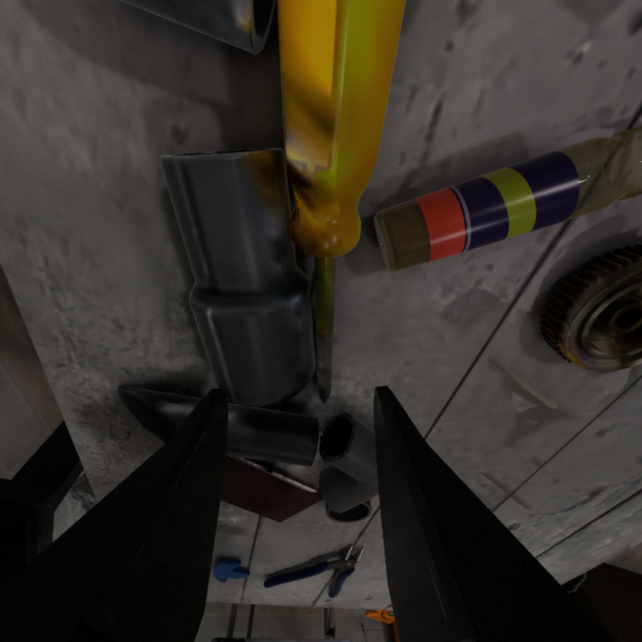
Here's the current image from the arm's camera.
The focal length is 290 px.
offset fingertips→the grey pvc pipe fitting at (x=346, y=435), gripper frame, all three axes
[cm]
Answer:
2.2 centimeters right, 5.8 centimeters down, 4.7 centimeters forward
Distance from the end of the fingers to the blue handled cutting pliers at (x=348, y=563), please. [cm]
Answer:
roughly 25.0 centimeters
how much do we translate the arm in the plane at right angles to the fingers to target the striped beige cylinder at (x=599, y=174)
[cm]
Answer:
8.8 centimeters right, 8.3 centimeters up
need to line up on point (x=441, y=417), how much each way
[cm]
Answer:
8.0 centimeters right, 4.7 centimeters down
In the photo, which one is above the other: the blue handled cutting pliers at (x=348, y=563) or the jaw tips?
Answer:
the jaw tips
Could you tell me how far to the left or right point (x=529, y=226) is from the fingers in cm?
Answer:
7.4 centimeters right
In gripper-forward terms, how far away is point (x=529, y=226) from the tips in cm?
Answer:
roughly 1.1 centimeters
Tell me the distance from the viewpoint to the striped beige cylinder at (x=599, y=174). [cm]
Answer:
roughly 8.5 centimeters
